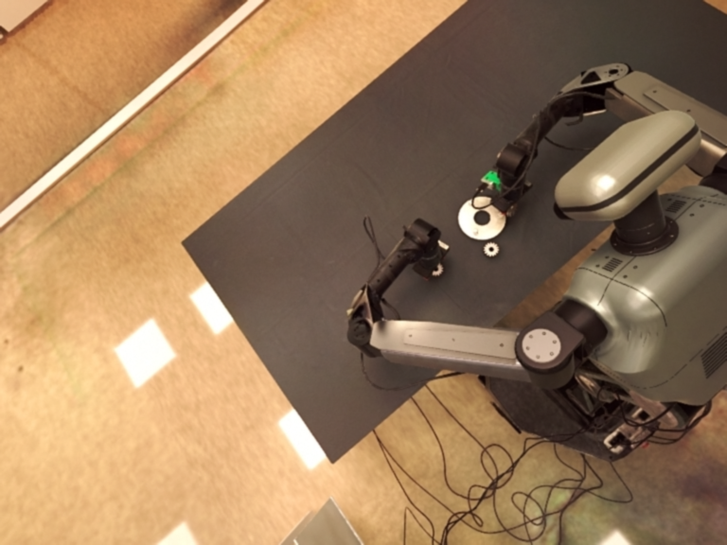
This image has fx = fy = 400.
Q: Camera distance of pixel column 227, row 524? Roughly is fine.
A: Seen from the camera, pixel column 227, row 524 lies at a depth of 2.0 meters.
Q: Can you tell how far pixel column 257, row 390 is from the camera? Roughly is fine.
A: The z-distance from the camera to pixel column 257, row 390 is 2.1 meters.
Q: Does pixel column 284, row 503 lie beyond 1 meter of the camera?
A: yes
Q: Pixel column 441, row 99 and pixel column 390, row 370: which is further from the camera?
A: Of pixel column 441, row 99 and pixel column 390, row 370, the camera is farther from pixel column 441, row 99.
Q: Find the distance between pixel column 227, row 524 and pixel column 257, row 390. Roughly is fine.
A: The distance separating pixel column 227, row 524 and pixel column 257, row 390 is roughly 0.7 meters.
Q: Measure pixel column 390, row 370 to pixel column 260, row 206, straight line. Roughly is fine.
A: Straight-line distance, pixel column 390, row 370 to pixel column 260, row 206: 0.7 meters.
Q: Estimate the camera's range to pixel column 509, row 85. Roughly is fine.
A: The z-distance from the camera to pixel column 509, row 85 is 1.3 meters.
